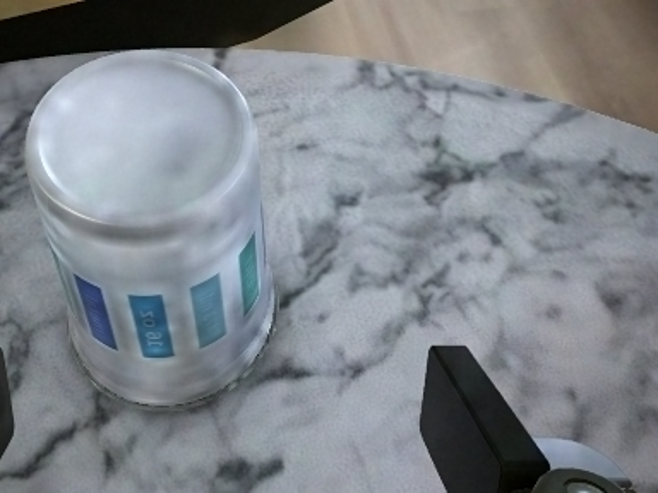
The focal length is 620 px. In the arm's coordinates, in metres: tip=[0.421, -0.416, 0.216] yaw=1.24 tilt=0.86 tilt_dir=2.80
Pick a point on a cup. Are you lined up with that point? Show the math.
Cup: at (161, 288)
Spot straight below the gripper: (224, 461)
Error right in the image ≈ -0.019 m
Error up in the image ≈ 0.033 m
Image right, in the arm's axes = (cos(yaw), sin(yaw)) = (cos(1.24), sin(1.24)) = (0.325, 0.946)
Image up, in the arm's axes = (-sin(yaw), cos(yaw)) = (-0.946, 0.325)
Move = error right * image right + error up * image up = -0.019 * (0.325, 0.946) + 0.033 * (-0.946, 0.325) = (-0.037, -0.007) m
Target = tip + move = (0.421, -0.416) + (-0.037, -0.007) = (0.384, -0.423) m
Length of the move = sqrt((-0.037)^2 + (-0.007)^2) = 0.038 m
Lined up (within 0.02 m)? 0.038 >= 0.02, so no
